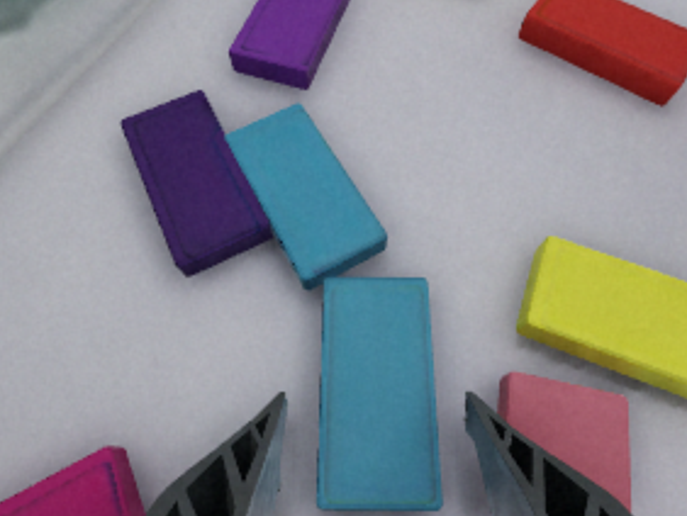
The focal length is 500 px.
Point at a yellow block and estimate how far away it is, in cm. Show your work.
Position in the image: (661, 312)
Opposite edges: (626, 374), (661, 273)
Size in the image = sqrt((661 - 626)**2 + (374 - 273)**2) = 107 px
Actual size ~ 3.1 cm
Depth = focal length * actual size / size in the image = 500 * 3.1 / 107 = 14.5 cm
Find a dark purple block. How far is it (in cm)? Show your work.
Position in the image: (200, 215)
Opposite edges: (151, 200), (238, 160)
Size in the image = sqrt((238 - 151)**2 + (200 - 160)**2) = 96 px
Actual size ~ 3.0 cm
Depth = focal length * actual size / size in the image = 500 * 3.0 / 96 = 15.6 cm
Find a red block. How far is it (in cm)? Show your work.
Position in the image: (615, 40)
Opposite edges: (593, 75), (628, 2)
Size in the image = sqrt((628 - 593)**2 + (75 - 2)**2) = 81 px
Actual size ~ 3.3 cm
Depth = focal length * actual size / size in the image = 500 * 3.3 / 81 = 20.4 cm
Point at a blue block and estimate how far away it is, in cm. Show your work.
Position in the image: (386, 441)
Opposite edges: (380, 278), (380, 511)
Size in the image = 511 - 278 = 233 px
Actual size ~ 5.9 cm
Depth = focal length * actual size / size in the image = 500 * 5.9 / 233 = 12.7 cm
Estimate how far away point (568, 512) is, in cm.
9.1
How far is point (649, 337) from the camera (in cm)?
13.8
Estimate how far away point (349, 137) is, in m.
0.18
